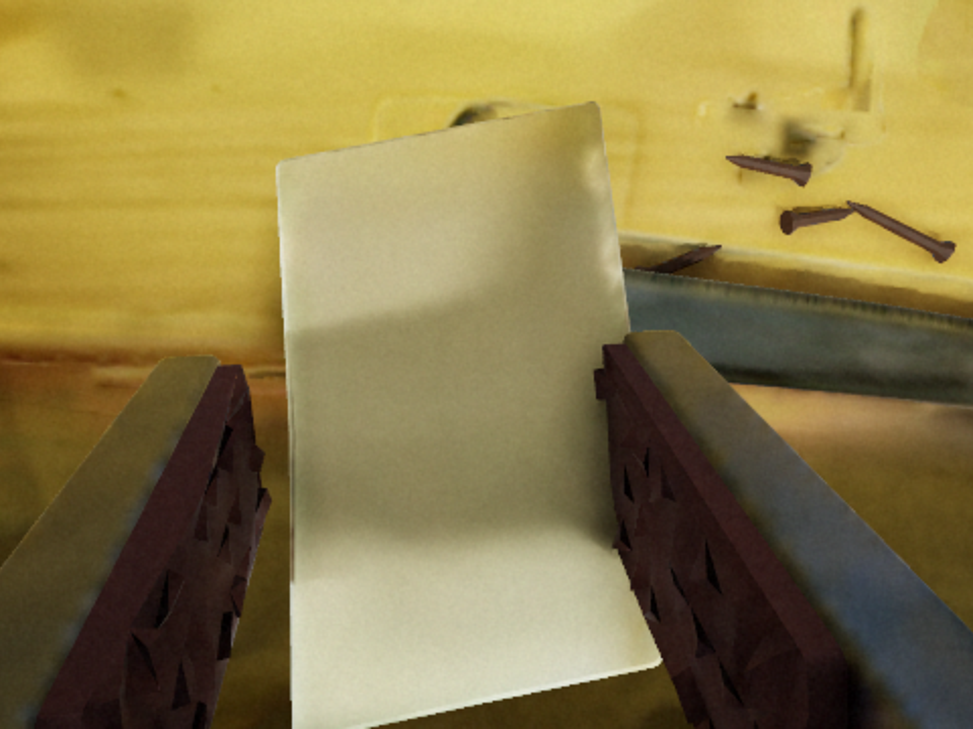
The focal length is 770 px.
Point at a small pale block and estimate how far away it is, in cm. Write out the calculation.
Position in the image: (420, 555)
Opposite edges: (423, 133), (478, 704)
Size in pixels = sqrt((478 - 423)^2 + (704 - 133)^2) = 574 px
True size: about 5.2 cm
Depth = focal length * true size / size in pixels = 770 * 5.2 / 574 = 7.0 cm
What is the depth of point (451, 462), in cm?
6.9
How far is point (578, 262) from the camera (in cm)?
7.3
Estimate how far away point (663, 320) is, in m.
0.232
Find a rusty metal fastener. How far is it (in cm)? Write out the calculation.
Position in the image: (789, 221)
Opposite edges: (778, 223), (845, 218)
Size in pixels = sqrt((845 - 778)^2 + (223 - 218)^2) = 67 px
True size: about 2.3 cm
Depth = focal length * true size / size in pixels = 770 * 2.3 / 67 = 26.4 cm
